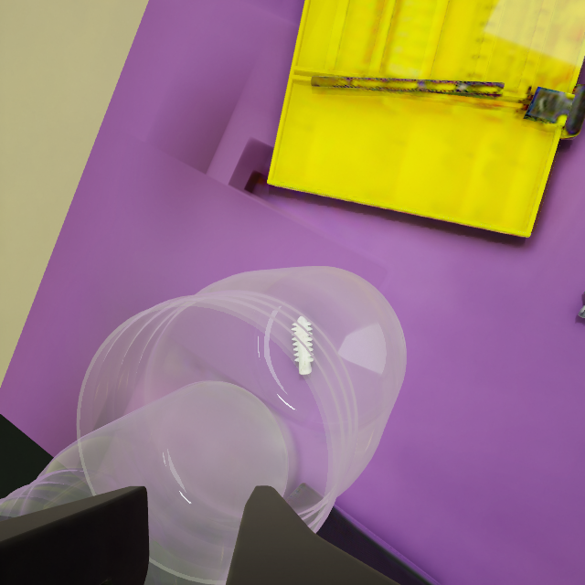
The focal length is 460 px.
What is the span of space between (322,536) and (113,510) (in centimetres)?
20.8

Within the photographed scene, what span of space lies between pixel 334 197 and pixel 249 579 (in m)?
0.232

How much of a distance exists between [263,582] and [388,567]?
0.830 ft

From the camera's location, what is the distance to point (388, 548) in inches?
9.94

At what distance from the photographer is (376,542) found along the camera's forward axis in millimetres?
252

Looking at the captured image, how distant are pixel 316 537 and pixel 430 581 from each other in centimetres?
25.6

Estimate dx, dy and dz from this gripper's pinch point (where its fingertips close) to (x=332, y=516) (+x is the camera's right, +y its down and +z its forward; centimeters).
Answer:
(3.7, 8.7, 17.8)

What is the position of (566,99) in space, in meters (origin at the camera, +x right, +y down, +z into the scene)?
(0.124, -0.088, 0.207)

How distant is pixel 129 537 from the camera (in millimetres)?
67

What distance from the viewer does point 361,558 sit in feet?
0.783

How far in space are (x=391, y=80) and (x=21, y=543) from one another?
239mm

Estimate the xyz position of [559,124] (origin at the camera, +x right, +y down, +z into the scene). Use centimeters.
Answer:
(12.3, -7.7, 20.9)

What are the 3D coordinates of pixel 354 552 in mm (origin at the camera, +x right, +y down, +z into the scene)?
(32, 137, 240)

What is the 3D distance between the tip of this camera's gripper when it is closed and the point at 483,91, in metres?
0.222

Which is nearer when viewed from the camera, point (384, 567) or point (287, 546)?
point (287, 546)

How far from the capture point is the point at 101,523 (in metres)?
0.057

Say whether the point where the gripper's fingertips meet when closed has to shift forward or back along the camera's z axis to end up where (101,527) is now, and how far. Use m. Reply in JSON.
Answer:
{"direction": "back", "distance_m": 0.019}

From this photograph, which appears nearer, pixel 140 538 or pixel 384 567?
pixel 140 538

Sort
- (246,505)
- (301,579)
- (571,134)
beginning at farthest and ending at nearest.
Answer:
(571,134), (246,505), (301,579)

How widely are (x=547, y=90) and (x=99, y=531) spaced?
0.241 metres

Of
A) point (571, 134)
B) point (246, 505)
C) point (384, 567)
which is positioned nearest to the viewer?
point (246, 505)

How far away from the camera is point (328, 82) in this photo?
0.239 meters

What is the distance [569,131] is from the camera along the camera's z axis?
0.685ft

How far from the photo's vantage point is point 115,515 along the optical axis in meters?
0.061

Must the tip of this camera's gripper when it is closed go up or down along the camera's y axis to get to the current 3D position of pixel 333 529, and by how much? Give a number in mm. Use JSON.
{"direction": "down", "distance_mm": 90}

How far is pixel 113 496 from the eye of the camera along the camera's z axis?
6.3 centimetres

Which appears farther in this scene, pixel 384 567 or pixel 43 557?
pixel 384 567
